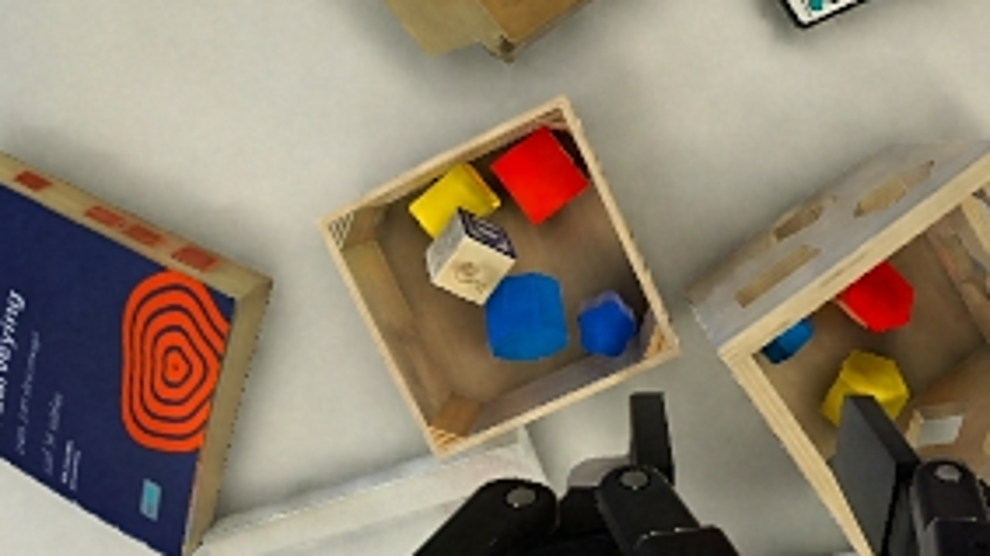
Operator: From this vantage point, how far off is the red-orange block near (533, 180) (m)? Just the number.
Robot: 0.375
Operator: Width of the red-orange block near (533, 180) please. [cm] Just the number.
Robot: 3.5
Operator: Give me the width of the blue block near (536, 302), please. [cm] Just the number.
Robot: 3.6
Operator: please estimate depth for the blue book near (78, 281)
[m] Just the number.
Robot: 0.362
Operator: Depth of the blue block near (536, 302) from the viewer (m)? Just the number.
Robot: 0.354
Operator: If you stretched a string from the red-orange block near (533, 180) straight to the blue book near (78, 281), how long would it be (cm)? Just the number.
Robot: 26.7
